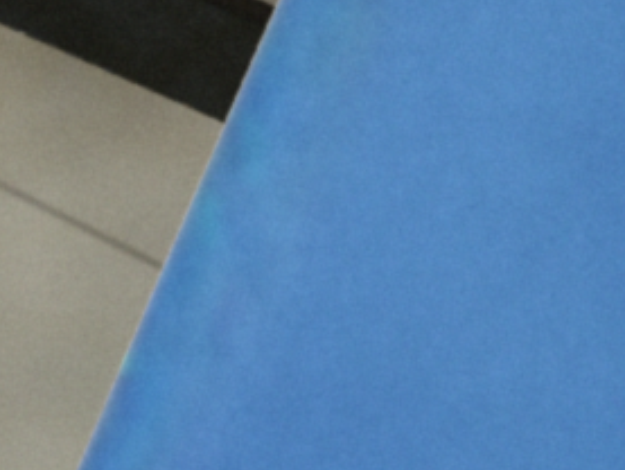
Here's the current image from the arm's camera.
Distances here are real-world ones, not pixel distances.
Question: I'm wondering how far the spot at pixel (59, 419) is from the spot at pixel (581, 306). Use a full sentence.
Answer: Measured point to point, the spot at pixel (581, 306) and the spot at pixel (59, 419) are 1171 mm apart.

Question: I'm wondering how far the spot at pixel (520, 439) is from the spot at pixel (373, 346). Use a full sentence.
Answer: Measured point to point, the spot at pixel (373, 346) and the spot at pixel (520, 439) are 28 mm apart.

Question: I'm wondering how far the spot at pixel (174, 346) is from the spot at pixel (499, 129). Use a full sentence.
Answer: Measured point to point, the spot at pixel (499, 129) and the spot at pixel (174, 346) are 70 mm apart.

